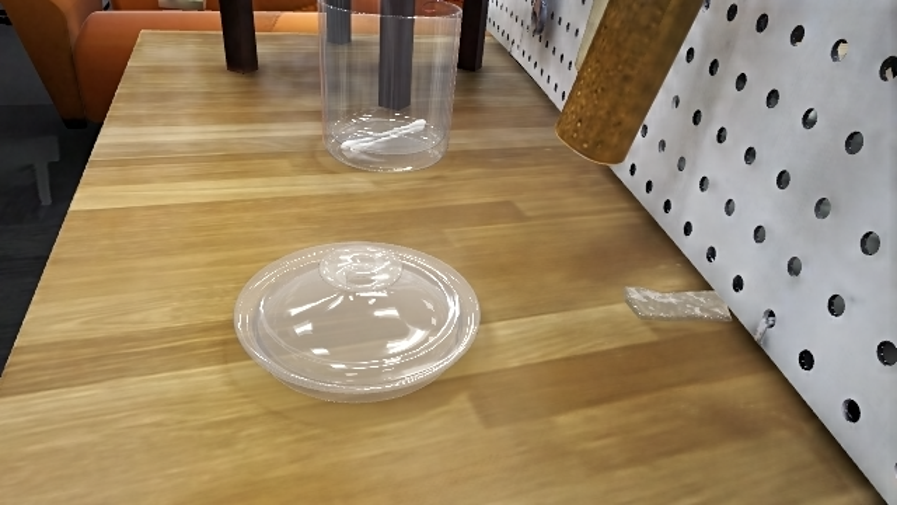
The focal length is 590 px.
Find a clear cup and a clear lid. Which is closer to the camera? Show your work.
Clear cup: pixel (386, 41), depth ≈ 32.5 cm
Clear lid: pixel (365, 314), depth ≈ 21.8 cm
Depths: 21.8 < 32.5
Answer: clear lid
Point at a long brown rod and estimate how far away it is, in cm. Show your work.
Location: (631, 59)
Opposite edges: (587, 50), (661, 87)
Span in pixels = sqrt((661 - 587)^2 + (87 - 50)^2) = 83 px
Real span ≈ 2.7 cm
Depth = focal length * real span / span in pixels = 590 * 2.7 / 83 = 19.2 cm
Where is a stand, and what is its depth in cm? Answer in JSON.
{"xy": [236, 39], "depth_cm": 51.7}
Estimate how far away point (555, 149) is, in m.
0.437
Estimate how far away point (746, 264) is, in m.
0.259
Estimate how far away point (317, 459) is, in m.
0.184
